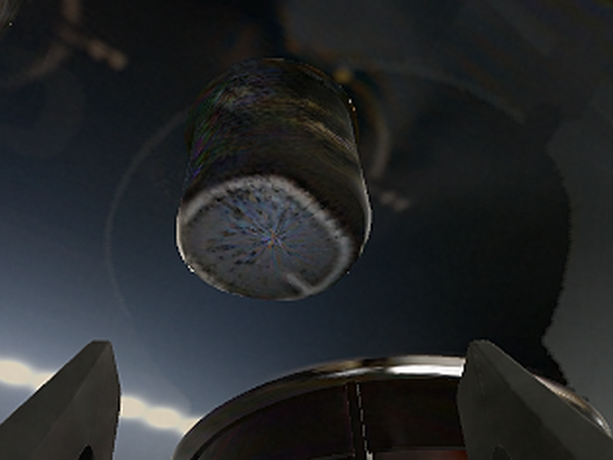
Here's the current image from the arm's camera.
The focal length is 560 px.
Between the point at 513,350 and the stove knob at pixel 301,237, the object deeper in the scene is the point at 513,350.
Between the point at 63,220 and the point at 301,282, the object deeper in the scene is the point at 63,220.
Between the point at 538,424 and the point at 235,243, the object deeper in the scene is the point at 235,243.
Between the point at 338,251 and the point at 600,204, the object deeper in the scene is the point at 600,204.
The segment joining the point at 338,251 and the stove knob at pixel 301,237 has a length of 0.9 cm.
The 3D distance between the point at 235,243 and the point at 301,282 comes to 2.0 cm.
